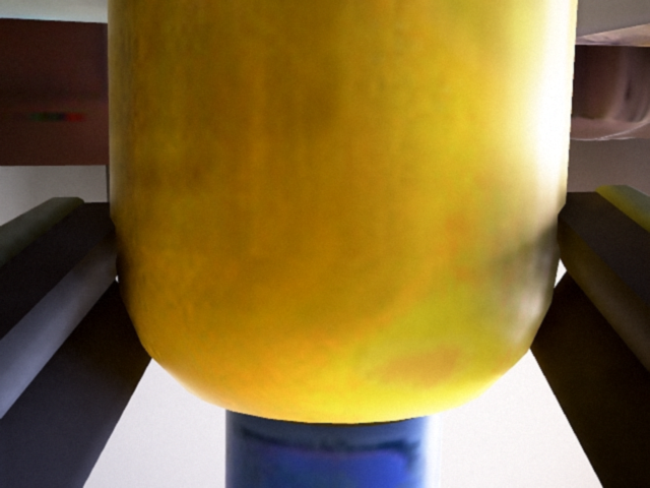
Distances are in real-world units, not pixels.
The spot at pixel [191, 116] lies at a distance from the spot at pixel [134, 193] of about 1.2 cm.
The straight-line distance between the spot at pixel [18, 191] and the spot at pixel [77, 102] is 70.8 cm.
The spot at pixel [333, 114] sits 6.9 cm from the camera.
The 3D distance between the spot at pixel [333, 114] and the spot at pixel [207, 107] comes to 1.2 cm.
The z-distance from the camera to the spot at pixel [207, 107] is 7.2 cm.
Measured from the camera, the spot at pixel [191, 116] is 7.3 cm away.
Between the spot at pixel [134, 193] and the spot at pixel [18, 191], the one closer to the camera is the spot at pixel [134, 193].
